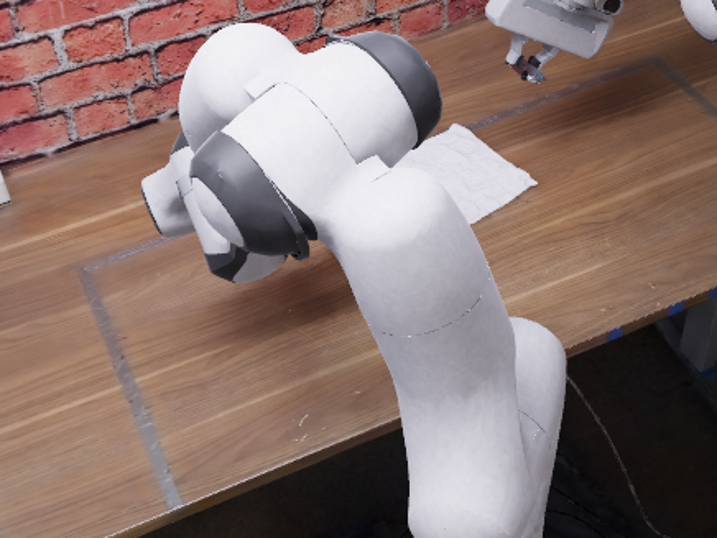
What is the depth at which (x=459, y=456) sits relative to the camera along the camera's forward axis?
971mm

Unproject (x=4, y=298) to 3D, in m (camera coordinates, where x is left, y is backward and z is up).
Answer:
(0.521, -1.717, -0.043)

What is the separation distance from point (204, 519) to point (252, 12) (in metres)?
1.090

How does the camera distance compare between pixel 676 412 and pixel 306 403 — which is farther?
pixel 676 412

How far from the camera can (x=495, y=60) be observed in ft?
6.732

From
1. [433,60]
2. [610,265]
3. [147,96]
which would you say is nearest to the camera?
[610,265]

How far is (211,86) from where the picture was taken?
0.960 m

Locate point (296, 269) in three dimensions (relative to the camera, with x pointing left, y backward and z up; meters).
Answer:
(0.091, -1.725, 0.000)

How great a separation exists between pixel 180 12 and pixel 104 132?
24.5 cm

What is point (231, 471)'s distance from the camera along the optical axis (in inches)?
58.42

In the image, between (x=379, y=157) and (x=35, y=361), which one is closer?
(x=379, y=157)

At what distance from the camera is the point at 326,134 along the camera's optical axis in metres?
0.889

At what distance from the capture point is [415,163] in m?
1.866

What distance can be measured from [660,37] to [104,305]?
1.082 meters

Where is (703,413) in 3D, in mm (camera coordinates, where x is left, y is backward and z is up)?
(-754, -2561, -317)

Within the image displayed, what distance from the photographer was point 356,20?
6.628 ft

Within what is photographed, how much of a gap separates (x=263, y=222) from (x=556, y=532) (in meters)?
1.669

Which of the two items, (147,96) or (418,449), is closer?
(418,449)

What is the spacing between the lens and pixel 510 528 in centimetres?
97.9

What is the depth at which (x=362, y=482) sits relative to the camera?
2.486 metres

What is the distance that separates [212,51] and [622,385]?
6.110ft

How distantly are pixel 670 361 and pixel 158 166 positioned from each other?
134.1cm

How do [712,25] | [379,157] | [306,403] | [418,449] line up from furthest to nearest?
[306,403] > [712,25] > [418,449] > [379,157]
